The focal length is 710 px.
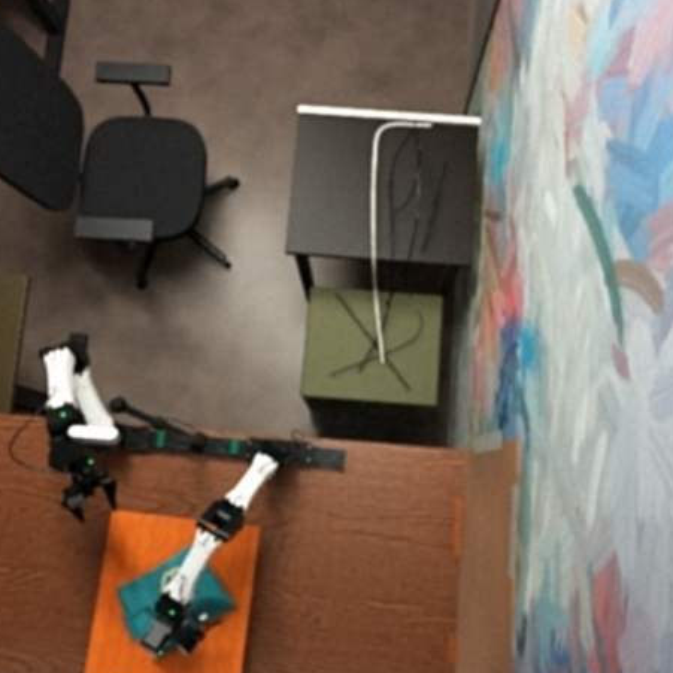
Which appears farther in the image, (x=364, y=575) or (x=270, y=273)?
(x=270, y=273)

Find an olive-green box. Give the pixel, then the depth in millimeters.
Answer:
[355,394], 2458 millimeters

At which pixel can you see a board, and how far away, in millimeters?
[118, 655], 1989 millimeters

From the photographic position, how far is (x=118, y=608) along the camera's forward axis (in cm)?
201.6

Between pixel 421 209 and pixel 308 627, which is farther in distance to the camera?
pixel 421 209

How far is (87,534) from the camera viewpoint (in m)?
2.15

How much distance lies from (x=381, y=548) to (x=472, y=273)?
103.5 centimetres

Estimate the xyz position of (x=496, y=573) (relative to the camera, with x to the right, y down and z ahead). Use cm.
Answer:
(38.0, 56.4, 166.6)

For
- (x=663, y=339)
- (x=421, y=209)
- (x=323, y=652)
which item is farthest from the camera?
(x=421, y=209)

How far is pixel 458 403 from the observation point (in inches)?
104.27

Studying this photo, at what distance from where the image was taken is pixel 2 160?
2169mm

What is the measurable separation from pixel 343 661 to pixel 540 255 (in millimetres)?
1314

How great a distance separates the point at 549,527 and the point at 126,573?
128.9cm

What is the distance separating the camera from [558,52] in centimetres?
151.7

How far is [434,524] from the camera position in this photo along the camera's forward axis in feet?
6.99

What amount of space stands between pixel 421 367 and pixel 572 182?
1.22 metres

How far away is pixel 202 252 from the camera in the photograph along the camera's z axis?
3.11 metres

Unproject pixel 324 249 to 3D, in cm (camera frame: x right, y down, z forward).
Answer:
(-3.9, -28.2, 232.1)

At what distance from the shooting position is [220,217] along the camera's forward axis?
314.0 cm
